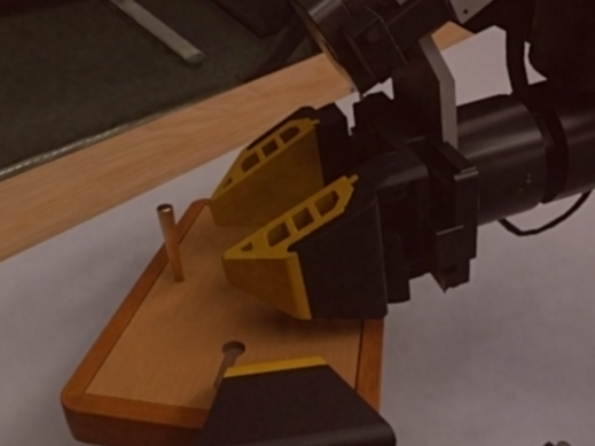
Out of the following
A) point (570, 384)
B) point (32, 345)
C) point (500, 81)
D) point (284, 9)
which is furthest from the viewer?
point (284, 9)

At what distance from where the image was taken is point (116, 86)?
155.3cm

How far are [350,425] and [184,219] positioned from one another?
19.4 cm

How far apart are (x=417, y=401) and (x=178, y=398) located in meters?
0.177

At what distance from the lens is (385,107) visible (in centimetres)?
25.8

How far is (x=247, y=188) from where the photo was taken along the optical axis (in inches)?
10.60

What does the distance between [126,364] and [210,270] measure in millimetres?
72

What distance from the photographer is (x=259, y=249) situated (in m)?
0.223

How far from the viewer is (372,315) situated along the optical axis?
237 millimetres

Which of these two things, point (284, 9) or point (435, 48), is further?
point (284, 9)

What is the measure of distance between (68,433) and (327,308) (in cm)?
16.2

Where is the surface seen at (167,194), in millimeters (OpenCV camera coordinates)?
(-97, -21, 427)

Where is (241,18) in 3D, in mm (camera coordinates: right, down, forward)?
(-187, -680, 1929)

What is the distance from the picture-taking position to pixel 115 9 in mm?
1856

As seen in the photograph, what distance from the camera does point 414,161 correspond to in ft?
0.705

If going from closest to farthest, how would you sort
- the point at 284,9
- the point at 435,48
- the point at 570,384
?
the point at 435,48, the point at 570,384, the point at 284,9

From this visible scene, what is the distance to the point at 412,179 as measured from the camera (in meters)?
0.210

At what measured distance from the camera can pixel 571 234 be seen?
48.0cm

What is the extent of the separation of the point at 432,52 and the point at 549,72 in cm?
6.3

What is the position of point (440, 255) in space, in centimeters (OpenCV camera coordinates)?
(5.7, 1.3, 22.4)

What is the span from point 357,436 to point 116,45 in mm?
1735

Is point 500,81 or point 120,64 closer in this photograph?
point 500,81

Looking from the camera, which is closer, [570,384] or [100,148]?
[570,384]
